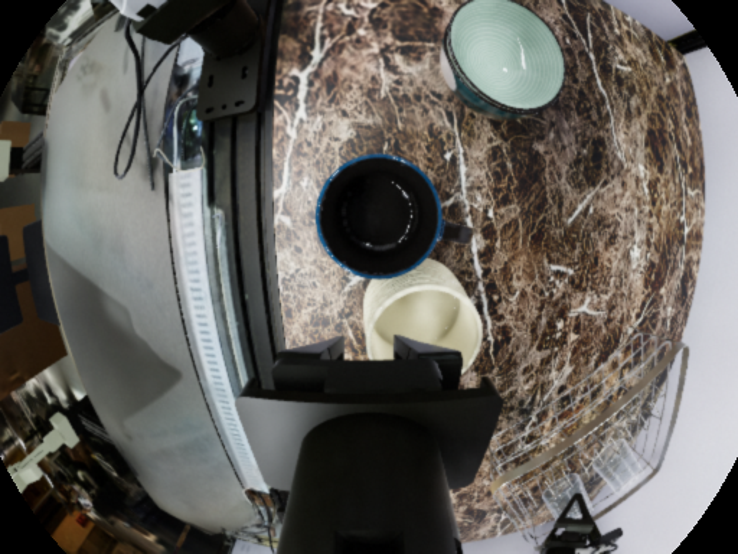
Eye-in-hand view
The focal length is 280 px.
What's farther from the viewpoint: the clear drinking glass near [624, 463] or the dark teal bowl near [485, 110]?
the clear drinking glass
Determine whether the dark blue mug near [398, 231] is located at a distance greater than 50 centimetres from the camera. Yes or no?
no
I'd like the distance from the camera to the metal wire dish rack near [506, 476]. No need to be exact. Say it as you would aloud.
twenty-three centimetres
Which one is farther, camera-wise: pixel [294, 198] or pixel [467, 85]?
pixel [294, 198]
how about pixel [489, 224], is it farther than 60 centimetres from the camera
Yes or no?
no
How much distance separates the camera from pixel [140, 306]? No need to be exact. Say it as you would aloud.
thirty centimetres
